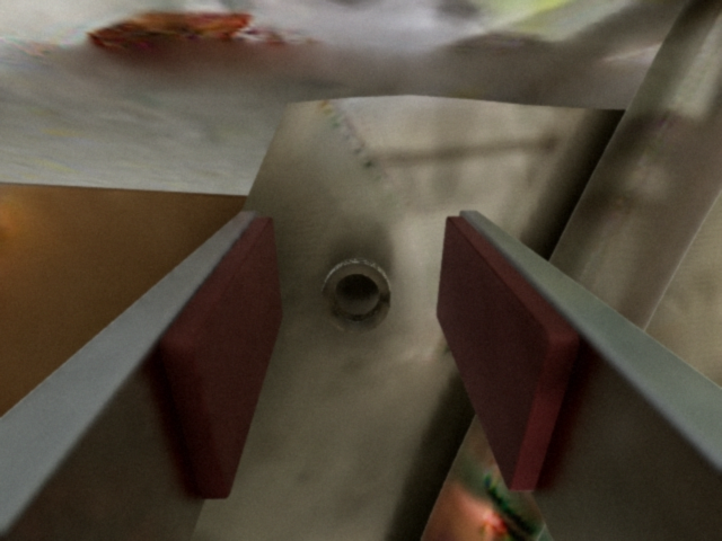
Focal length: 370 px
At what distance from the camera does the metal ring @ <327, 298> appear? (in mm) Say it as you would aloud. Ninety-three millimetres
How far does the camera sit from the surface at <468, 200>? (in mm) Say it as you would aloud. One hundred six millimetres
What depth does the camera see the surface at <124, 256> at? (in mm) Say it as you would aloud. One hundred four millimetres
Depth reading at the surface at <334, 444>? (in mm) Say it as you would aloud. One hundred five millimetres
